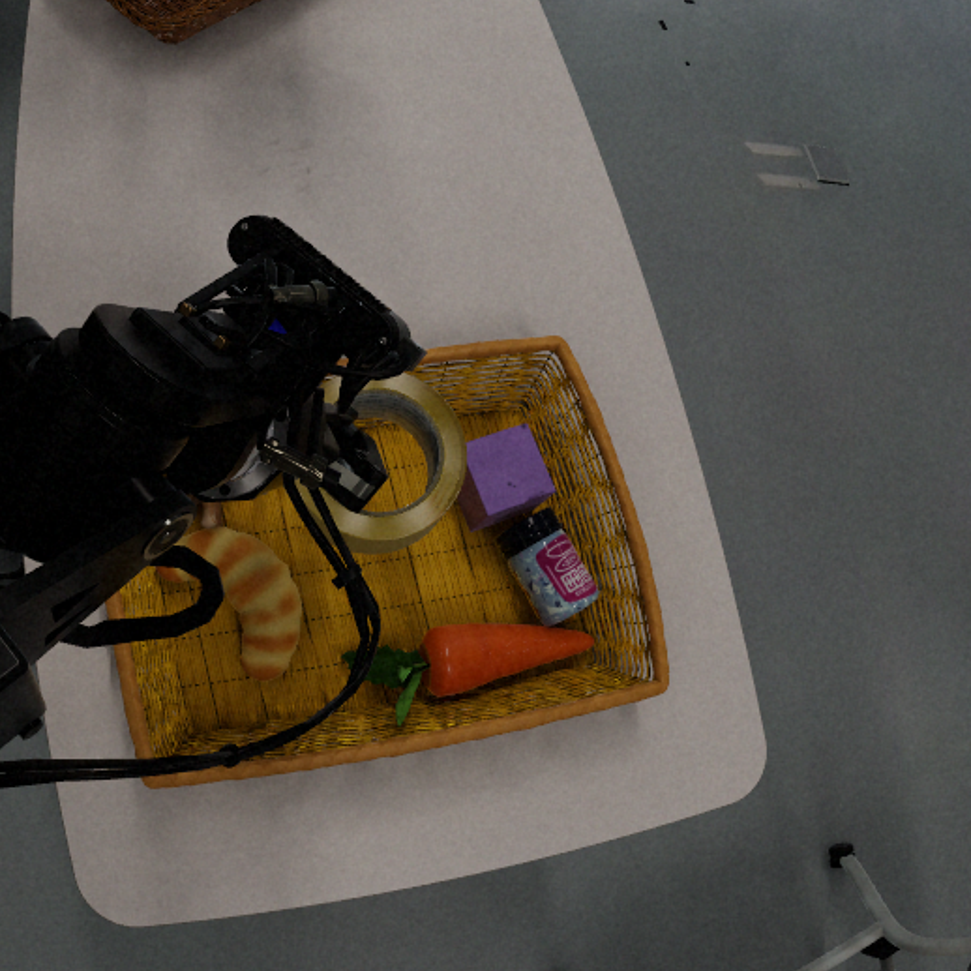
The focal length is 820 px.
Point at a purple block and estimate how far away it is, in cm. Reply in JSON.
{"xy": [488, 495], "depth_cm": 60.7}
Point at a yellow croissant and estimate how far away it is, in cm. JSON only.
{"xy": [240, 568], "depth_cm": 58.0}
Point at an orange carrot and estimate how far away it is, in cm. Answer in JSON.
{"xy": [486, 660], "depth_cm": 58.5}
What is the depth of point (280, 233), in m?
0.33
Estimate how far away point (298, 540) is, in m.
0.63
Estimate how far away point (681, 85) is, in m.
1.87
